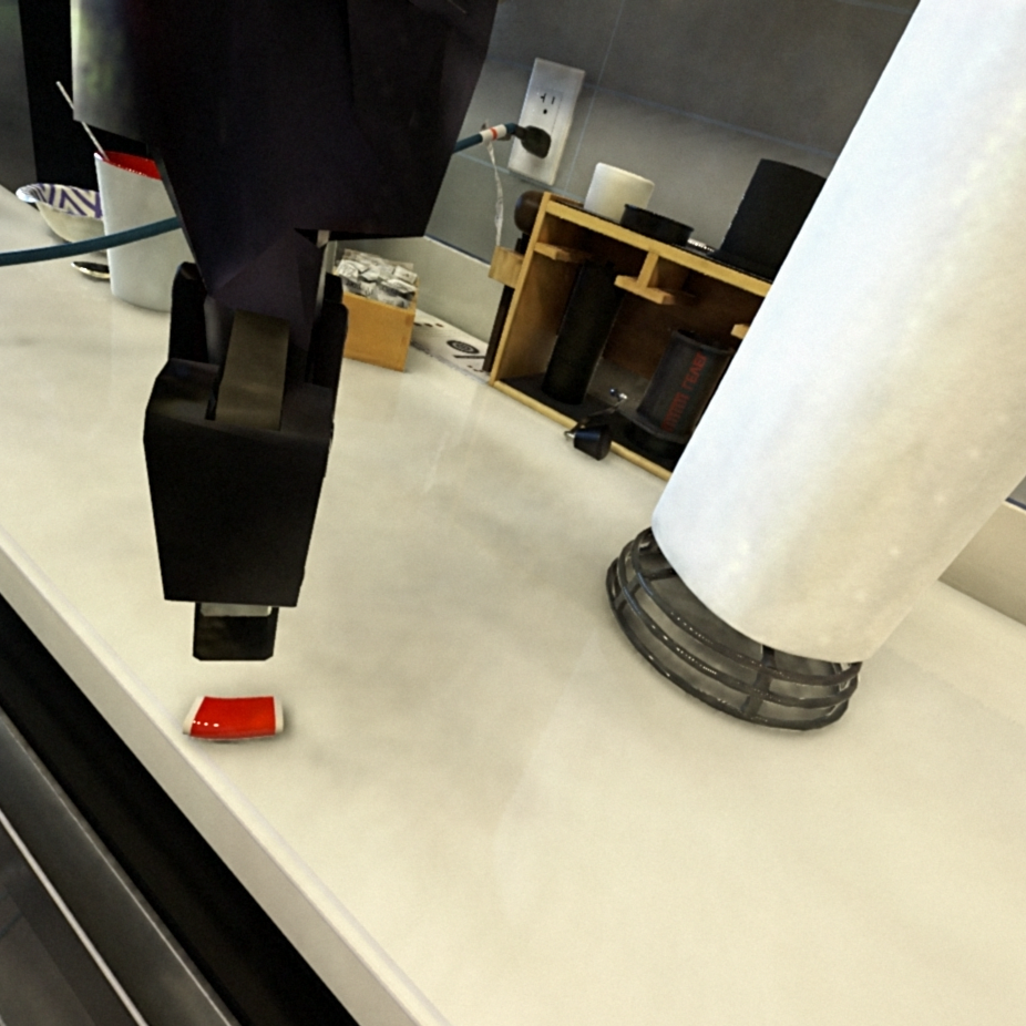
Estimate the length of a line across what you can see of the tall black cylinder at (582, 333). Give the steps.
True size: about 15.0 cm
Endpoints: (556, 399), (611, 261)
Size in the image = sqrt((611 - 556)^2 + (399 - 261)^2) = 149 px
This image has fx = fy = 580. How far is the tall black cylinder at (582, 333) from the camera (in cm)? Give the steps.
Depth = focal length * true size / size in the image = 580 * 15.0 / 149 = 58.4 cm
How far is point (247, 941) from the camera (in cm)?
21.6
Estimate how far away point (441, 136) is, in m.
0.113
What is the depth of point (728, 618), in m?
0.308
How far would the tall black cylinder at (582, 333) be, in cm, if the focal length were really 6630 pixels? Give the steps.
Depth = focal length * true size / size in the image = 6630 * 15.0 / 149 = 667.4 cm
